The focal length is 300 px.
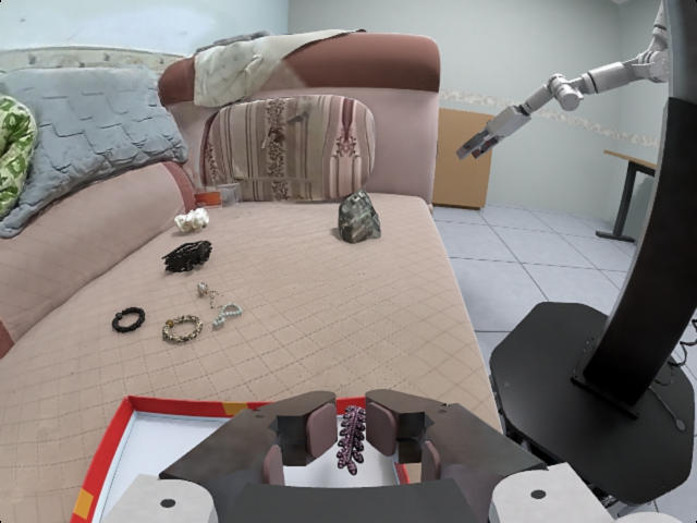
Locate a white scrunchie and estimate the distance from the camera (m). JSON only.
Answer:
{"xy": [203, 220], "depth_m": 0.688}

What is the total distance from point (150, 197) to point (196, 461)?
2.732 ft

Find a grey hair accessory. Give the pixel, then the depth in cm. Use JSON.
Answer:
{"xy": [355, 208], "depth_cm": 67.8}

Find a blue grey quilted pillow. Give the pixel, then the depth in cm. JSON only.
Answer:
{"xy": [97, 120], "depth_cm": 47.8}

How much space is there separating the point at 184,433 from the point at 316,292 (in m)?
0.300

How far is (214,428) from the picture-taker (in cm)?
23.6

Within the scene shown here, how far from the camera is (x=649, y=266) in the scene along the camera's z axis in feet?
0.965

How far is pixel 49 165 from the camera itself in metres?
0.364

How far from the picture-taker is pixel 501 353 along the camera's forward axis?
0.522 m

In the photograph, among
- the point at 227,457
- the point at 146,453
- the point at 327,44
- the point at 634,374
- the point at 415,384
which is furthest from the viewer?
the point at 327,44

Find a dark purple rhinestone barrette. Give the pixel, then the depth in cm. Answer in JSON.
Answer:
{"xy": [355, 416], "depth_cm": 19.4}

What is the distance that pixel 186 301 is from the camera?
43.7 cm

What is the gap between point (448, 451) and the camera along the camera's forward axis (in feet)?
0.308

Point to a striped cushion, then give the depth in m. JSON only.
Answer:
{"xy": [291, 146], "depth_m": 0.865}

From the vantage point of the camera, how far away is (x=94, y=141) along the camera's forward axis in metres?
0.486

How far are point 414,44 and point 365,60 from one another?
0.602 feet

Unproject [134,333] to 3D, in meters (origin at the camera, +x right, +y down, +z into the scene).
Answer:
(-0.311, 0.105, 0.349)

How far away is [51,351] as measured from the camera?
279mm

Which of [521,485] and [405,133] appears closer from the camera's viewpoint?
[521,485]

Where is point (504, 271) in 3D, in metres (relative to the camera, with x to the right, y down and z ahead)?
(0.784, 0.052, 1.362)

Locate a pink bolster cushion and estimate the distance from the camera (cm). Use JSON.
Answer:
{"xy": [110, 218], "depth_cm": 55.8}

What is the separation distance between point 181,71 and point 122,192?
0.668 meters

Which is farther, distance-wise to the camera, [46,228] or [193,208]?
[193,208]
